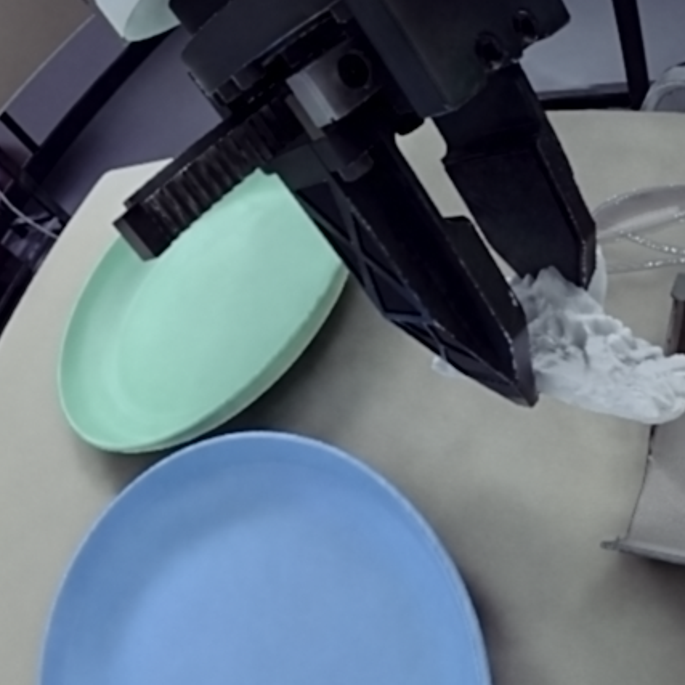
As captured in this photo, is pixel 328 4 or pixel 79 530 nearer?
pixel 328 4

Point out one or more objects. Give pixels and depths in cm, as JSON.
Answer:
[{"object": "white crumpled tissue", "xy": [594, 376], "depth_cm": 11.5}]

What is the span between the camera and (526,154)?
0.359 feet

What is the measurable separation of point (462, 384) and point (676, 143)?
0.487 feet

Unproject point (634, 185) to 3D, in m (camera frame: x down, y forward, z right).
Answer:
(-0.069, 0.226, 0.120)

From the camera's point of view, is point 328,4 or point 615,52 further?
point 615,52

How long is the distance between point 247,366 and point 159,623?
0.379 feet

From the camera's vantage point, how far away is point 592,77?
1489 mm

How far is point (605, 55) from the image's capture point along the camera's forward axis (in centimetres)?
152.7

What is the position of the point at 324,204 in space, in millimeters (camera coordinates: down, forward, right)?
(-24, 104, -3)

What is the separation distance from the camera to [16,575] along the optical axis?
0.926 feet

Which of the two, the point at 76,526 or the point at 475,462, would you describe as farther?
the point at 76,526

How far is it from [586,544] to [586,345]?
76 mm

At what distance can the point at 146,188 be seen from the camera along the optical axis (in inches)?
3.89

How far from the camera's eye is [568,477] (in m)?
0.17

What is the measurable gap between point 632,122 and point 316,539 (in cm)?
23.0

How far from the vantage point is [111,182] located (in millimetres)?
486

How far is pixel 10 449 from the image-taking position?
13.64 inches
